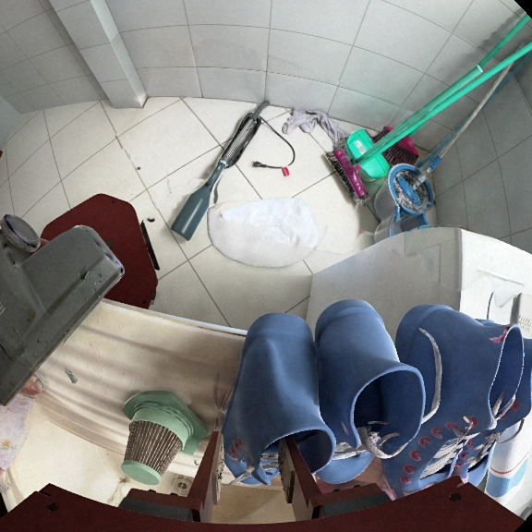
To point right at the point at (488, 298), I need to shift three hundred fifteen millimetres right and seventy-six millimetres up.
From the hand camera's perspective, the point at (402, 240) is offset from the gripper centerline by one hundred eighty-seven millimetres up.
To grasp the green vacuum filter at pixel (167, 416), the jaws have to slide left.
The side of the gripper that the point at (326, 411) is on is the right.
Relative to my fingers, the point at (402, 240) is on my right.
